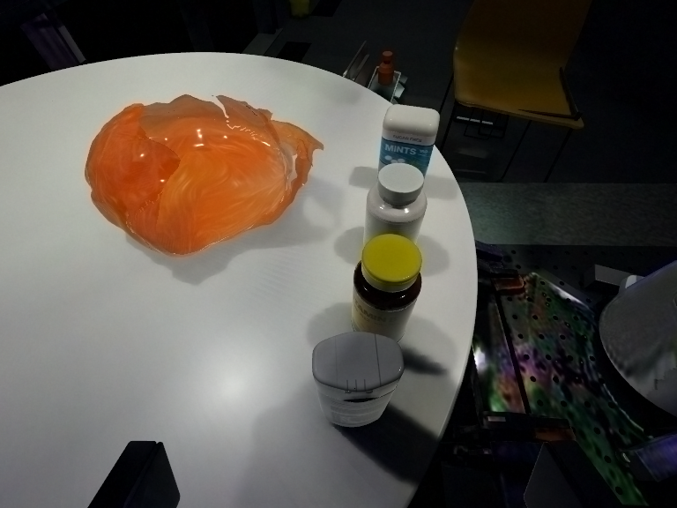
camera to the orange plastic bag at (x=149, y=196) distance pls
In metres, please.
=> Around 0.289 metres.
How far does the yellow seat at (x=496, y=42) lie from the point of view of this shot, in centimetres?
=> 121.7 centimetres.
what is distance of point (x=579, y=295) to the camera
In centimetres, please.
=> 42.7 centimetres or so.
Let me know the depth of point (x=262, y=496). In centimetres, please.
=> Around 22.4 centimetres.
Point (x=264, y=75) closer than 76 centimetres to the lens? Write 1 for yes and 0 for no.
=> 1
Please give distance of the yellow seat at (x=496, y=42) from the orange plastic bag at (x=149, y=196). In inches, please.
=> approx 55.8 inches
